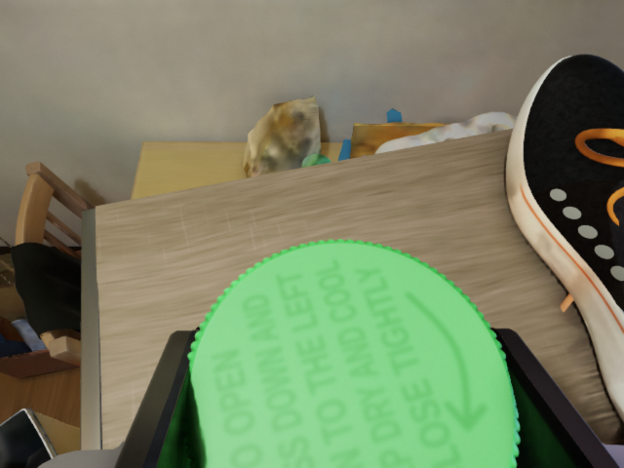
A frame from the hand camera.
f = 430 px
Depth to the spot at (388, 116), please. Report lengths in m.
Maybe 0.95 m.
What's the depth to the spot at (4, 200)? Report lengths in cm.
The depth is 142 cm.
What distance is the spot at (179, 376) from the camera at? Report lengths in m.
Somewhere near 0.07 m.
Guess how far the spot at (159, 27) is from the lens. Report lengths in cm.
It's about 88 cm away.
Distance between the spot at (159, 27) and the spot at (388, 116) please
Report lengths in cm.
They're about 51 cm apart.
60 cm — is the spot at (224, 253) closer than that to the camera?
yep
